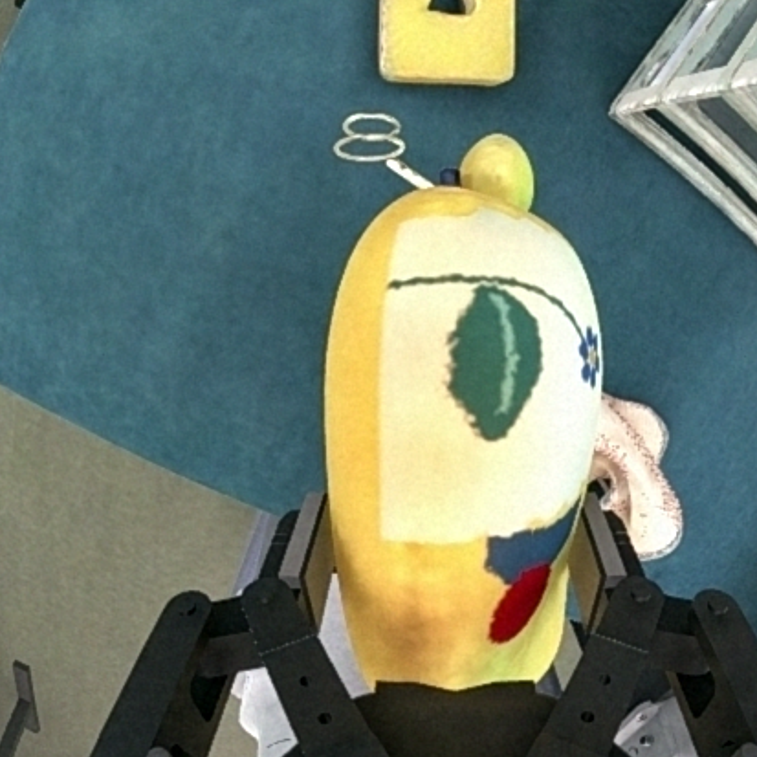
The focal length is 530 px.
Distance from the jaw tips to the yellow sponge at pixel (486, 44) along the approach axis in mm?
175 mm
In the left-right direction, how far is the yellow sponge from the fingers in mm?
right: 20 mm
How far above or below the gripper's pointing line is the yellow sponge in the wrist camera image in mm?
up: 166 mm
